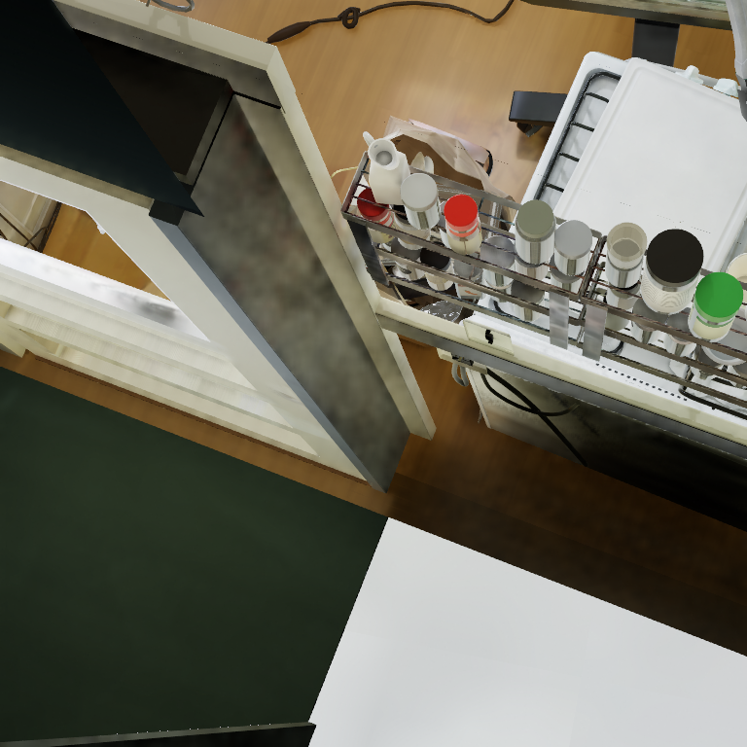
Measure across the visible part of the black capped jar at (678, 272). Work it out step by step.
True size ~ 6.2 cm
Endpoints: (643, 264), (698, 278)
Apparent size = sqrt((698 - 643)**2 + (278 - 264)**2) = 57 px
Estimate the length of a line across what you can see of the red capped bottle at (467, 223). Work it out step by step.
True size ~ 4.1 cm
Endpoints: (445, 227), (480, 222)
Apparent size = sqrt((480 - 445)**2 + (227 - 222)**2) = 35 px
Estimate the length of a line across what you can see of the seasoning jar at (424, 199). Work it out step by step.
True size ~ 4.2 cm
Endpoints: (404, 206), (437, 195)
Apparent size = sqrt((437 - 404)**2 + (206 - 195)**2) = 35 px
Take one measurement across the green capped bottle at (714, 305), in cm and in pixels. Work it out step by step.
True size ~ 4.9 cm
Endpoints: (693, 299), (736, 313)
Apparent size = sqrt((736 - 693)**2 + (313 - 299)**2) = 45 px
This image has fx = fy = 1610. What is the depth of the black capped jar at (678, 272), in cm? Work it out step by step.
Depth = focal length * true size / apparent size = 1610 * 6.2 / 57 = 175.1 cm
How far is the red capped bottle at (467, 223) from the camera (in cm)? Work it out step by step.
Depth = focal length * true size / apparent size = 1610 * 4.1 / 35 = 188.6 cm
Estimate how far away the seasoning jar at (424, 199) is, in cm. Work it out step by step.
Depth = focal length * true size / apparent size = 1610 * 4.2 / 35 = 193.2 cm
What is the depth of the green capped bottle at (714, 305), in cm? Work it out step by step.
Depth = focal length * true size / apparent size = 1610 * 4.9 / 45 = 175.3 cm
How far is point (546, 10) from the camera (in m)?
3.795
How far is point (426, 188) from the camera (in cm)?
190.2
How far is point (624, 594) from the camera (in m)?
3.495
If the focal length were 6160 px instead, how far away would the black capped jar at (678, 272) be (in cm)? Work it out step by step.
Depth = focal length * true size / apparent size = 6160 * 6.2 / 57 = 670.0 cm
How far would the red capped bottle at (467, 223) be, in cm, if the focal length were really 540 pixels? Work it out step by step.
Depth = focal length * true size / apparent size = 540 * 4.1 / 35 = 63.3 cm
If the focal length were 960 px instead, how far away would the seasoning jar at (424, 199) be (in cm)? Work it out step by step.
Depth = focal length * true size / apparent size = 960 * 4.2 / 35 = 115.2 cm
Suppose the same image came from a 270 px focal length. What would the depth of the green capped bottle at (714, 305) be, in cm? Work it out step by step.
Depth = focal length * true size / apparent size = 270 * 4.9 / 45 = 29.4 cm
